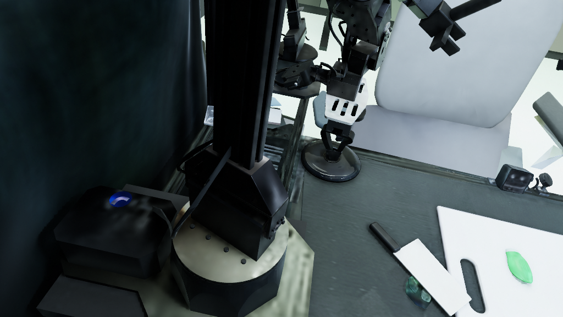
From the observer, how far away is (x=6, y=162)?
285 mm

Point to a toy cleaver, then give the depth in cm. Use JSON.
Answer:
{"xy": [450, 293], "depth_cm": 44.6}

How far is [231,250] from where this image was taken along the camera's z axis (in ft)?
1.09

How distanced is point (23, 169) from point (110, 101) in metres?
0.12

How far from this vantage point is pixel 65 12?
309 mm

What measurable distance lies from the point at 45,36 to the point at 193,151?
0.17 m

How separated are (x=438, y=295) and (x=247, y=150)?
1.172 feet

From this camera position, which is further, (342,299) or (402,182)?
(402,182)

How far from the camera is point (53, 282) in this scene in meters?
0.42

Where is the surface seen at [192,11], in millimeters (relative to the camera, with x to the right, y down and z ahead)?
(-145, -237, 527)

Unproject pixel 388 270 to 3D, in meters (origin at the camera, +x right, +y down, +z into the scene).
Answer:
(0.154, 0.161, 0.468)

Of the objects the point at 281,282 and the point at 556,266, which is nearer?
the point at 281,282

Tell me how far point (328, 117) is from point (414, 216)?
0.23m

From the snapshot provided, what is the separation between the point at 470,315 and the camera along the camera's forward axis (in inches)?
16.86

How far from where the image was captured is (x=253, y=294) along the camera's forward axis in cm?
33.1

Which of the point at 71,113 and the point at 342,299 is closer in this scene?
the point at 71,113

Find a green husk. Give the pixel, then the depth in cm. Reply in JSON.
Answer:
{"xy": [522, 267], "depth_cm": 48.0}

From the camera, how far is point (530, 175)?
2.003ft

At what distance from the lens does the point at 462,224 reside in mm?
542
